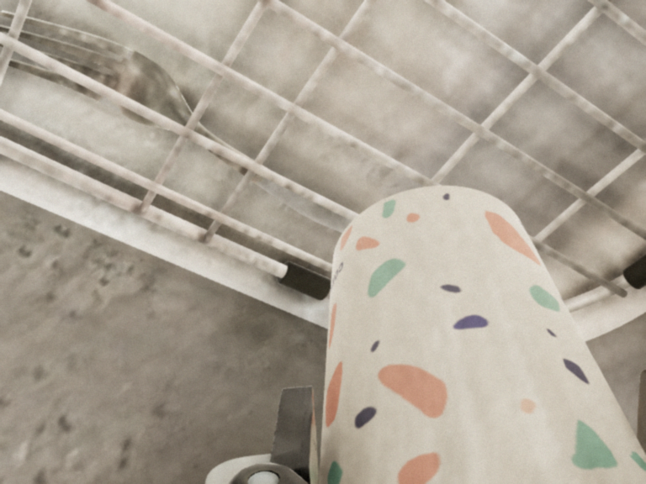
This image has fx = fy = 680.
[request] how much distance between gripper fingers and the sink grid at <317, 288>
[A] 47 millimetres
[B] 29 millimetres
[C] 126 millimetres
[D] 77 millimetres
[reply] [C] 126 millimetres
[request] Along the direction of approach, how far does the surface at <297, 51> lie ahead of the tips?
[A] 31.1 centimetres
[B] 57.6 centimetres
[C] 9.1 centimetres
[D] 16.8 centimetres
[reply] [C] 9.1 centimetres
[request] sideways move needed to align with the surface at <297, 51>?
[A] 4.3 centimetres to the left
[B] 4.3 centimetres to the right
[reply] [A] 4.3 centimetres to the left
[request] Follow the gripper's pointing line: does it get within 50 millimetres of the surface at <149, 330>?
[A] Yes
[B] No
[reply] [B] No
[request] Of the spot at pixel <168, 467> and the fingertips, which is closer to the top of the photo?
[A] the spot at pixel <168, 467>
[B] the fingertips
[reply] [B] the fingertips
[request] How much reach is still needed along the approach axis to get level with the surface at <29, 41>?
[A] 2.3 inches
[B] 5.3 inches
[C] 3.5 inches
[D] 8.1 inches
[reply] [C] 3.5 inches
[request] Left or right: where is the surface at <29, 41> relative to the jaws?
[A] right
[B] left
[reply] [B] left
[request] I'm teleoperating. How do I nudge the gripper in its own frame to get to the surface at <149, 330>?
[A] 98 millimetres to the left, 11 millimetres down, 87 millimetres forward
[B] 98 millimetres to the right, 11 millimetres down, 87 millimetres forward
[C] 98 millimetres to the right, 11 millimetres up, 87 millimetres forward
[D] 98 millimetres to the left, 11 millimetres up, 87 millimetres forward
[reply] [A] 98 millimetres to the left, 11 millimetres down, 87 millimetres forward
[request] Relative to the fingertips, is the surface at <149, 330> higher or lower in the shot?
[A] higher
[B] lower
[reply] [A] higher
